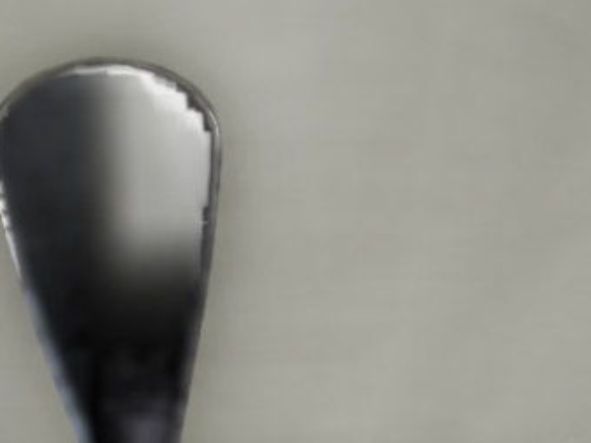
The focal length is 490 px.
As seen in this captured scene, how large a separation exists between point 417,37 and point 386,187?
2.0 cm

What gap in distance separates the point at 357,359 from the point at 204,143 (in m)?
0.051

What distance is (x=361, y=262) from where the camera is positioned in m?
0.069

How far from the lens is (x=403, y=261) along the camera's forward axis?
0.071 m

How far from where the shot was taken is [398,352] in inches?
3.06

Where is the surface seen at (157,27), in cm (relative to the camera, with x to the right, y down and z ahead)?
(-1.5, -2.3, 5.2)

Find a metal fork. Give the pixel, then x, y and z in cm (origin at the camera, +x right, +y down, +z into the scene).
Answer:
(124, 211), at (-1.4, -0.1, 3.8)

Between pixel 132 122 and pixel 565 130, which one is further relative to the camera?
pixel 565 130

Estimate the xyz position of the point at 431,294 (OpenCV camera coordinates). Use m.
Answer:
(0.022, 0.011, 0.074)

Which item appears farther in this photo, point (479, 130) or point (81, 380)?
point (479, 130)

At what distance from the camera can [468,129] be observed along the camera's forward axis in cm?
6.4

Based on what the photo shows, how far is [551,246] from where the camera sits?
7.5 cm

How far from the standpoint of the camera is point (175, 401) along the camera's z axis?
4.8cm

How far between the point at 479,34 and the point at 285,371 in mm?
58

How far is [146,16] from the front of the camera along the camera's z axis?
0.168 feet

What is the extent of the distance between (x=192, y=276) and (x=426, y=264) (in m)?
0.041

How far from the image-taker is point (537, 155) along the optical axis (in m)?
0.068
